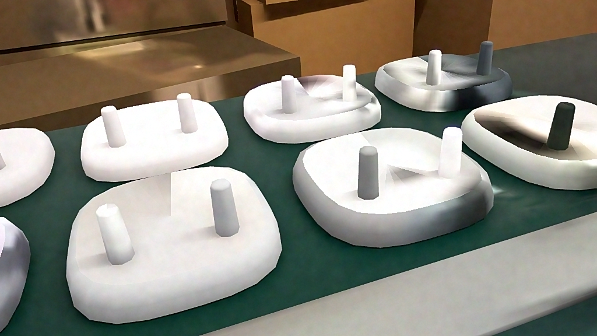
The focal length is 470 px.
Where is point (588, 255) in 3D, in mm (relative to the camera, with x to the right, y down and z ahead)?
(139, 42, 226)

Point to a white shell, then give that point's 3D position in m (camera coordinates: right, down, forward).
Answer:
[376, 196], at (0.042, 0.015, 0.255)

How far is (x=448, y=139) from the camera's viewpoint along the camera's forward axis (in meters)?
0.258

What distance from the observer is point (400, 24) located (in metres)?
1.448

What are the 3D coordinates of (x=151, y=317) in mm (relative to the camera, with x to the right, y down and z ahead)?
(-65, 66, 209)

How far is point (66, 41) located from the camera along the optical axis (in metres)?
1.108

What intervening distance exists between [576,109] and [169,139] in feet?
0.960

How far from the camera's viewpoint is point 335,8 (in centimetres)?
135.4

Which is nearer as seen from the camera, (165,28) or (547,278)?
(547,278)

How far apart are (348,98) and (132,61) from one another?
0.695 metres

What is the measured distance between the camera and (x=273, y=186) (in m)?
0.303

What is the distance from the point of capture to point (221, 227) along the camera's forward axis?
0.757ft

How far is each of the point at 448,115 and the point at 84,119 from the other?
1.919 ft

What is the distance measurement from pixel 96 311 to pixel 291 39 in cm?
122.3

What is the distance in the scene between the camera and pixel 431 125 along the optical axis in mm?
370

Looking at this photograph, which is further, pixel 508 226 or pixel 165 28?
pixel 165 28

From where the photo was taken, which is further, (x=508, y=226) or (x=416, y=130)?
(x=416, y=130)

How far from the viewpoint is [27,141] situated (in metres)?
0.352
